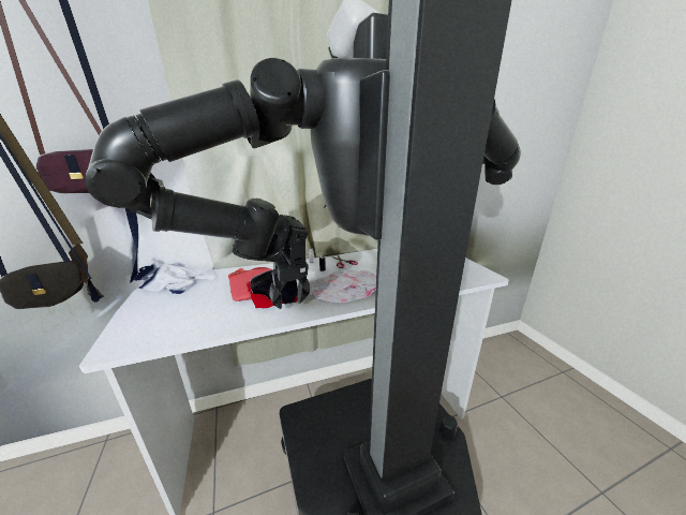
Of the spot at pixel x=551, y=476 and the coral folded shirt @ x=241, y=287, which lies nearer to the camera?

The coral folded shirt @ x=241, y=287

dist the white shirt @ x=182, y=275 to the coral folded shirt @ x=241, y=287 in millimetres?

Around 240 millimetres

The spot at pixel x=585, y=235 — depth in millimetres?

Around 1479 millimetres

Estimate the camera's range to the white shirt @ x=182, y=275. Measure in millimetres.

Around 1007 millimetres

Under 440 millimetres from the camera, the dark brown hanging bag @ x=61, y=285?

Nope

